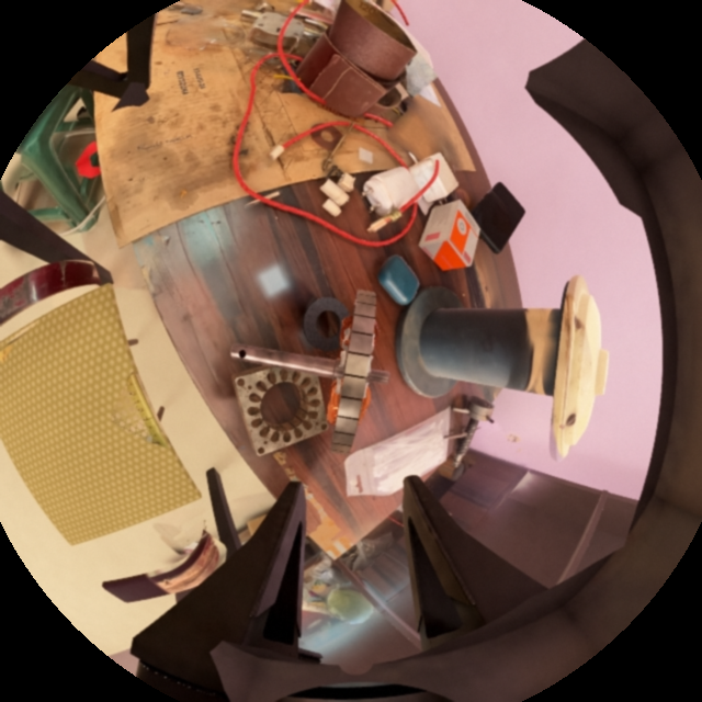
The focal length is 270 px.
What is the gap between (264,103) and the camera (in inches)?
7.48

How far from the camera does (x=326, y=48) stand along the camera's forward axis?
5.74 inches

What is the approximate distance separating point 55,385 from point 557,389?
0.70 meters

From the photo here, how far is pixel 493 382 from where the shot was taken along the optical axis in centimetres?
25.3

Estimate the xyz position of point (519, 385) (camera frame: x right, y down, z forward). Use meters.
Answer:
(0.164, 0.034, 0.226)

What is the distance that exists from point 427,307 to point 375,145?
0.727ft

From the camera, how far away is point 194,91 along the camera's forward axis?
0.482ft

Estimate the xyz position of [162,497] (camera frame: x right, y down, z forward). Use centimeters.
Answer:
(-38.8, 30.2, 40.2)

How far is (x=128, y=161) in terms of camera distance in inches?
5.29

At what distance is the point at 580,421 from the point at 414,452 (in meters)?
0.22

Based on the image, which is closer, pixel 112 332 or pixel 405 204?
pixel 405 204

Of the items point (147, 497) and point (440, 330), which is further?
point (147, 497)

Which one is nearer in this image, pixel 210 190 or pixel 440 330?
pixel 210 190

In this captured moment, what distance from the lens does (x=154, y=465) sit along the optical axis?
1.297ft

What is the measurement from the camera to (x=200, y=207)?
181 millimetres

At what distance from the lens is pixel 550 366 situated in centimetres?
18.7

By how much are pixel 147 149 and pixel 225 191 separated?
0.09m
